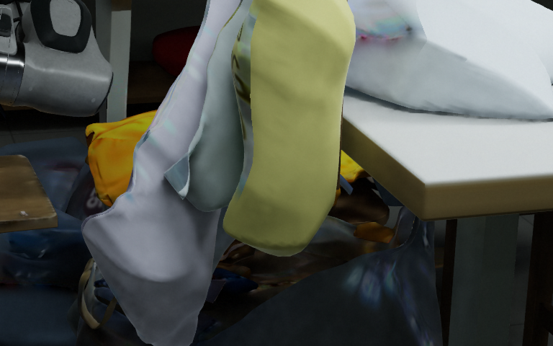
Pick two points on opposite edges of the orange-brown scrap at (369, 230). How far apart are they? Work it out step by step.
Actual size ≈ 5.9 cm
Edge pixels: (356, 228), (393, 235)
Size in the image = √((393 - 356)² + (235 - 228)²) = 38 px
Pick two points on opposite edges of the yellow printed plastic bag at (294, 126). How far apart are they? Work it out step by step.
Actual size ≈ 10.4 cm
Edge pixels: (240, 119), (340, 132)
Size in the image = √((340 - 240)² + (132 - 119)²) = 101 px
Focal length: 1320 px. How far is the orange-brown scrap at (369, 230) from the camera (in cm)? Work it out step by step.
Distance from the camera = focal length · actual size / size in the image = 1320 · 5.9 / 38 = 204.9 cm
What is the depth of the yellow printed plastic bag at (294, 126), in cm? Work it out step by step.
Distance from the camera = focal length · actual size / size in the image = 1320 · 10.4 / 101 = 135.9 cm
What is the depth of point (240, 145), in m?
1.415
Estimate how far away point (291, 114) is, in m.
1.323
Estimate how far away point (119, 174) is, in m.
2.028
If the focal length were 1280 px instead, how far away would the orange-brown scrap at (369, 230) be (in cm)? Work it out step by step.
Distance from the camera = focal length · actual size / size in the image = 1280 · 5.9 / 38 = 198.7 cm
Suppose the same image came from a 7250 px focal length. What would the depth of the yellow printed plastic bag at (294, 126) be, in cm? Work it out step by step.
Distance from the camera = focal length · actual size / size in the image = 7250 · 10.4 / 101 = 746.5 cm
